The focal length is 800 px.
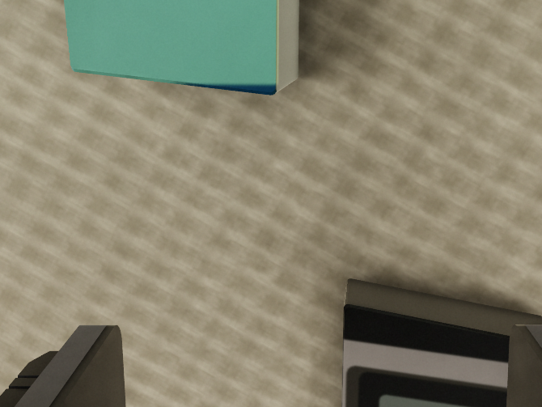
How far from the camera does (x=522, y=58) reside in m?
0.206

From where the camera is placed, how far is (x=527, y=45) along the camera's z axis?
20.5 centimetres

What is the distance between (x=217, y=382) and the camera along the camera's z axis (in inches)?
9.28

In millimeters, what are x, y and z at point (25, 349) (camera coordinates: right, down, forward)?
(-73, 43, 241)

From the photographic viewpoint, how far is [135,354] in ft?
0.778

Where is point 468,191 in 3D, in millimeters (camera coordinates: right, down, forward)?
(53, -3, 215)

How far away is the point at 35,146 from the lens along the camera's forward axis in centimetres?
22.7

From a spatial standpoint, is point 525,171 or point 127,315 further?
point 127,315

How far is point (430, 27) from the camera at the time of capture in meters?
0.207

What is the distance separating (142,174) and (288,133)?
43 millimetres

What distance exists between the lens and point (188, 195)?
225 mm

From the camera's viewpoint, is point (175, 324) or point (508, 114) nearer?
point (508, 114)

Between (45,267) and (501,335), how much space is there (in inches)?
5.06

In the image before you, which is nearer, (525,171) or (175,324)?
(525,171)

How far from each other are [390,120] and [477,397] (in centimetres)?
7.5

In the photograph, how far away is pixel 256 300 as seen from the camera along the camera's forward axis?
22.9 centimetres

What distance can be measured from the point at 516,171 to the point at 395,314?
0.051 m

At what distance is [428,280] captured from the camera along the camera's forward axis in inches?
8.71

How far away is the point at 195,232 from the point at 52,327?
2.08 inches

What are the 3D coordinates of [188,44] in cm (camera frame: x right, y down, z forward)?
(-1.7, -3.3, 16.6)

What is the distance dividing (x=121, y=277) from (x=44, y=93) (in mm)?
56
